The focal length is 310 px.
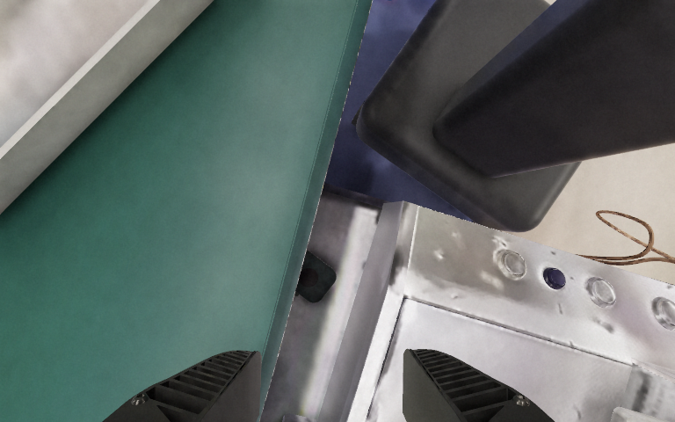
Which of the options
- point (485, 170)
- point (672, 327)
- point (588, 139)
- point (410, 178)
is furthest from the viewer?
point (410, 178)

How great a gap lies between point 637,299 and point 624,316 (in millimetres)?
20

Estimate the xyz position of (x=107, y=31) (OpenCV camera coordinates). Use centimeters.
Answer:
(-10.9, -8.6, 14.6)

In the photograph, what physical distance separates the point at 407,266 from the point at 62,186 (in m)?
0.193

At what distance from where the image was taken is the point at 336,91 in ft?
0.509

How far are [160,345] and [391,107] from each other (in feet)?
1.960

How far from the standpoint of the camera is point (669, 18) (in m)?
0.220

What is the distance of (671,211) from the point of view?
93.4cm

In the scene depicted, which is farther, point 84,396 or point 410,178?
point 410,178

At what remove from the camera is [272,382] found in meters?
0.295

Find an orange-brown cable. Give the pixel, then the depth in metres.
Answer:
[628,258], 0.420 metres

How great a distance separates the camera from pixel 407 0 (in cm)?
89.8

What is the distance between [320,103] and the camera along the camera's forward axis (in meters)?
0.154

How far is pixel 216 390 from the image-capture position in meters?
0.089

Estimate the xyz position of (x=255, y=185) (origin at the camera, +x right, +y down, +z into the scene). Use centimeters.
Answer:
(-4.1, -1.3, 15.3)

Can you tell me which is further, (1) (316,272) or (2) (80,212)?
(1) (316,272)

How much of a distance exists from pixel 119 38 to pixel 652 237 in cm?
59.1

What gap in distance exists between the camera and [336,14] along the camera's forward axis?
0.155 metres
